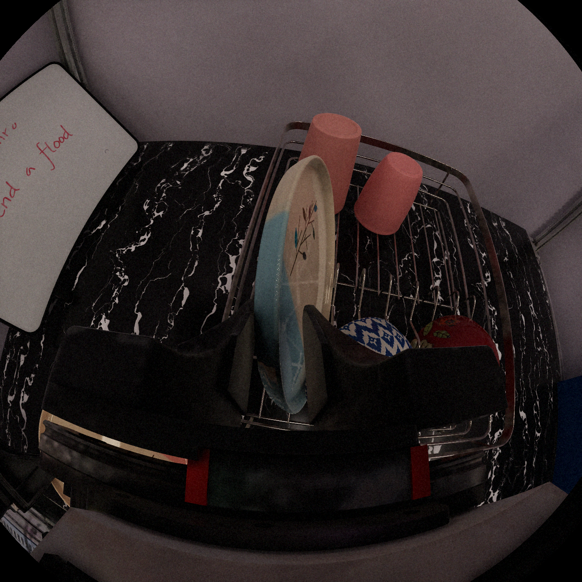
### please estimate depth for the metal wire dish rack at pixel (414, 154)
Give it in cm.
32.8 centimeters or so.

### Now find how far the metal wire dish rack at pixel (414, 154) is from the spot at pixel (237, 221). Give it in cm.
Best guess: 29.8 centimeters.

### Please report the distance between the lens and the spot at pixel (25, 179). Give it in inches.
8.2 inches or so.

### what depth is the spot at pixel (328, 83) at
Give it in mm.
Roughly 332 millimeters.

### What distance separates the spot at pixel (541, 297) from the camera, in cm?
It's about 39.5 centimeters away.

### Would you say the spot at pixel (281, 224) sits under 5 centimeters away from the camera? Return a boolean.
false

